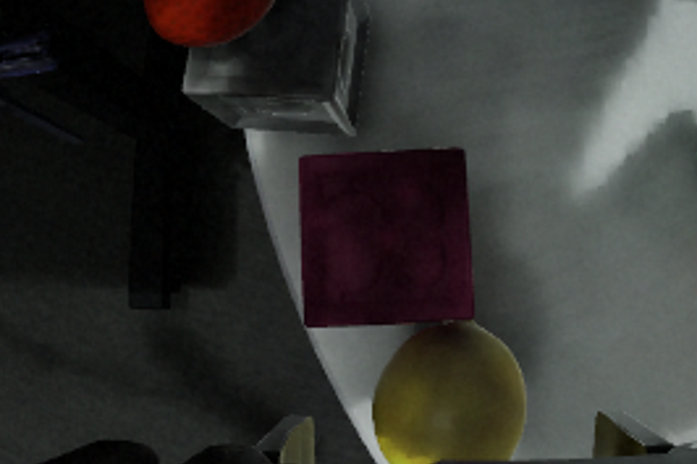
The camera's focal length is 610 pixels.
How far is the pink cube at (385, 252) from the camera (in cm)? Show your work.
Physical span ≈ 5.4 cm
Edge pixels: (380, 152), (389, 324)
Span in pixels = sqrt((389 - 380)^2 + (324 - 152)^2) = 172 px
Distance from the camera = focal length * physical span / span in pixels = 610 * 5.4 / 172 = 19.2 cm
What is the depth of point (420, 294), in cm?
18.8
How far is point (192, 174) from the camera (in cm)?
100.3
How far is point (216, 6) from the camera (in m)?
0.17
